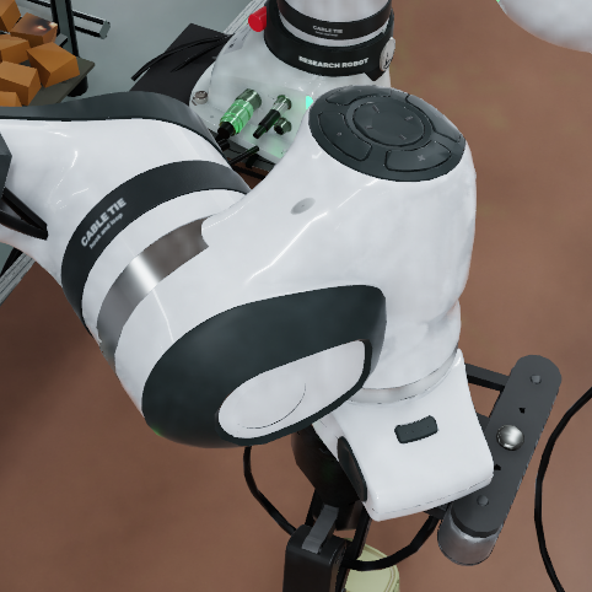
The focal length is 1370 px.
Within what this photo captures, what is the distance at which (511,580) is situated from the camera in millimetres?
1124

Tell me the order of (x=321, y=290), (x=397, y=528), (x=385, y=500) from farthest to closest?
(x=397, y=528) > (x=385, y=500) > (x=321, y=290)

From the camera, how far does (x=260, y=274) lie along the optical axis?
0.565m

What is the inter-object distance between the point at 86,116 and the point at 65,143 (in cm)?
2.0

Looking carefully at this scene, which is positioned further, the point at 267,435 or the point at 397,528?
the point at 397,528

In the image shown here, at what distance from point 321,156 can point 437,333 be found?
12.2 cm

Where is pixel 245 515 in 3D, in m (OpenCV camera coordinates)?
(-0.042, 0.184, 1.170)

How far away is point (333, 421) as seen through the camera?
0.665 metres

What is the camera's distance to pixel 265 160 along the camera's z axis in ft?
4.662

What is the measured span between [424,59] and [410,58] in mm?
16

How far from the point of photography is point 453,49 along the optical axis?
1586 mm

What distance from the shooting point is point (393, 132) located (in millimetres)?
581

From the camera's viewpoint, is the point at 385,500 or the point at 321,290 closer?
the point at 321,290

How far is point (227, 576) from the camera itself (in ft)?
3.714

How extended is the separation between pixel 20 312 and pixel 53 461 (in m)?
0.177

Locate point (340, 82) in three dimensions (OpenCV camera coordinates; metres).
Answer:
(0.044, -0.212, 1.356)

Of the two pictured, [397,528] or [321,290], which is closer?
[321,290]

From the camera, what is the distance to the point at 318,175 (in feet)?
1.867

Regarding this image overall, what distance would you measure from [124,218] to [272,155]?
829 mm

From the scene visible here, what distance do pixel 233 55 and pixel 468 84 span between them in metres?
0.291

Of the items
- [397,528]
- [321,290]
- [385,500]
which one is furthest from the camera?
[397,528]

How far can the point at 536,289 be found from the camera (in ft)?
4.381

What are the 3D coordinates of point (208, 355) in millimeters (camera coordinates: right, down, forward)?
(-35, 24, 558)
